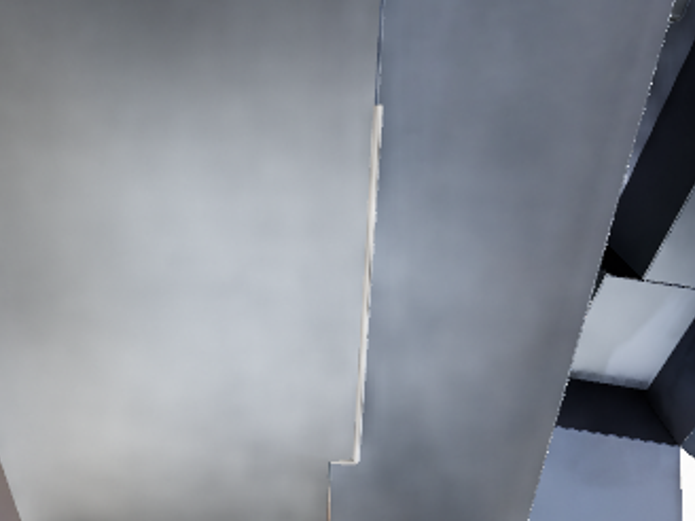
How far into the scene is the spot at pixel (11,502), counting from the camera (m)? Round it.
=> Approx. 0.18 meters
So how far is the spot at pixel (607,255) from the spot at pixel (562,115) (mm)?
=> Approx. 174 millimeters
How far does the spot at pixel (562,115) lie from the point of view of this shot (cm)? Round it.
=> Approx. 6 centimeters
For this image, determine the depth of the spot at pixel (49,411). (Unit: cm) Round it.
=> Approx. 6 centimeters
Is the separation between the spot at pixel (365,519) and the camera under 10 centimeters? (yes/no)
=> Yes
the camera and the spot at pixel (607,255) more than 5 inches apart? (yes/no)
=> Yes
